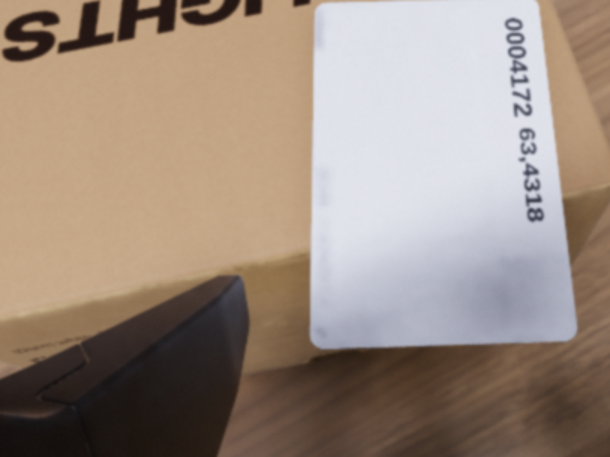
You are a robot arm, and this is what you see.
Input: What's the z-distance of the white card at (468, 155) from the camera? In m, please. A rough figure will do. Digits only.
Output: 0.14
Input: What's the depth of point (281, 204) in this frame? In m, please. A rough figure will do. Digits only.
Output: 0.14
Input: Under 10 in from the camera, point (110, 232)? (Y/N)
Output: Y
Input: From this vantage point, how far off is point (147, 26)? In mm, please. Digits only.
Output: 164
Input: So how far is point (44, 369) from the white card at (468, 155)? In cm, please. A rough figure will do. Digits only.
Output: 10
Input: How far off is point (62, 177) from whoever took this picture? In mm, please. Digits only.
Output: 150
